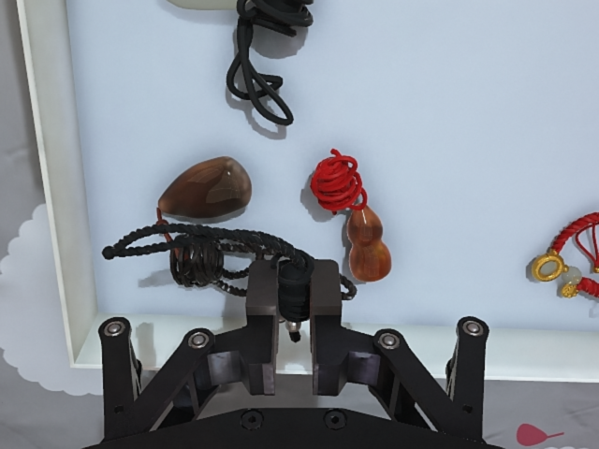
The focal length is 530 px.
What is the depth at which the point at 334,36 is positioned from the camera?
18.3 cm

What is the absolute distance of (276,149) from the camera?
201 mm

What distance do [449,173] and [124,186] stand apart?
5.04 inches

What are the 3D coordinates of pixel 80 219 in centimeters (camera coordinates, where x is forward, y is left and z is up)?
(19.9, 8.3, 0.2)

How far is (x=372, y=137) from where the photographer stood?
7.94 inches

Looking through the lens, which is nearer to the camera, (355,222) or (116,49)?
(116,49)

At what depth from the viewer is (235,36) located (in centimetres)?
18.0

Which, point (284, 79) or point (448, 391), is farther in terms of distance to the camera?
point (284, 79)

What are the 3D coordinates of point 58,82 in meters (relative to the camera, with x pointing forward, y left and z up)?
(0.169, 0.077, 0.045)

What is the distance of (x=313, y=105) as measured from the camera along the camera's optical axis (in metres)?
0.19

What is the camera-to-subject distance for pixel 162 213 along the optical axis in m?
0.21

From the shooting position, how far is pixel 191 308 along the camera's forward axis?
0.23 metres

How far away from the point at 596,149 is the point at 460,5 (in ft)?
0.27

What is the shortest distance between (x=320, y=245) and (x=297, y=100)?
63 millimetres

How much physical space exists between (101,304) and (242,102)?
11.0cm

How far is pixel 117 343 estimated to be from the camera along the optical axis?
12.3cm

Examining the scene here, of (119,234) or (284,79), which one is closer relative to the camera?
(284,79)
